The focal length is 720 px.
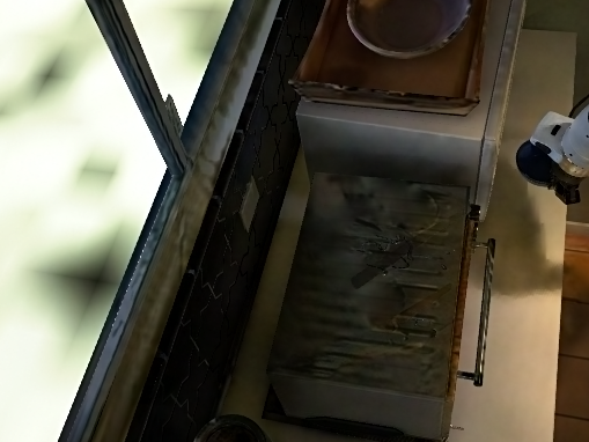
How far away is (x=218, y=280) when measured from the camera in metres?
1.363

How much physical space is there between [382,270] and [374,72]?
1.404ft

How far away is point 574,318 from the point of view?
2.416 m

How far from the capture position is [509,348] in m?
1.425

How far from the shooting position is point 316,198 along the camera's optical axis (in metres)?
1.375

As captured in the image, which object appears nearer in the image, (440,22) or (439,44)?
(439,44)

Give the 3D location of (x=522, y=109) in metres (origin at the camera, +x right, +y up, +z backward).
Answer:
(0.553, 0.271, -1.744)

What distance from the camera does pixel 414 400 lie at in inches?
45.77

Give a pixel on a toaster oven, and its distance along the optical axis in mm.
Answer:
(345,343), 1206 mm

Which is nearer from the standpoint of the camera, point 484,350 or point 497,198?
point 484,350

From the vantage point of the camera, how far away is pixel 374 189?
1.368 metres

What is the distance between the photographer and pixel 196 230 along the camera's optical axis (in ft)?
4.197

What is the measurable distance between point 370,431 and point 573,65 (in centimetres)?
106.0

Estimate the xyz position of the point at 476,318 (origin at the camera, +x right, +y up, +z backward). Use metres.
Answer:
(0.372, -0.200, -1.469)

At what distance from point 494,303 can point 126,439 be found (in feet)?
2.593

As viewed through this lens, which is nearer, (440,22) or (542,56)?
(440,22)

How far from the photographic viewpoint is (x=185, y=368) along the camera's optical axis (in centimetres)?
125.6

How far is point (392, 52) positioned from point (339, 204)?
0.315 m
